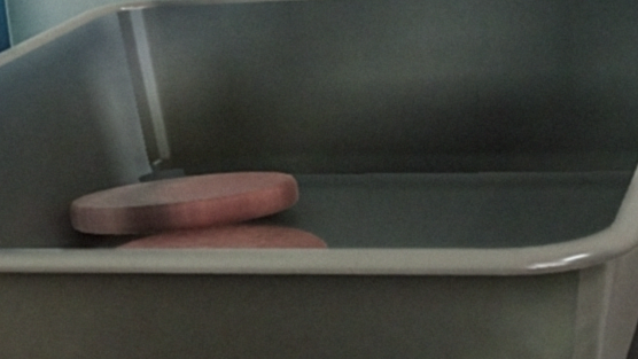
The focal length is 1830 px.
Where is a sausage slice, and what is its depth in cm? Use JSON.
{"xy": [163, 212], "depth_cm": 45.9}
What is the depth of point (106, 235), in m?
0.497
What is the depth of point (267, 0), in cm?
53.3
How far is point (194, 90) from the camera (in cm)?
54.4
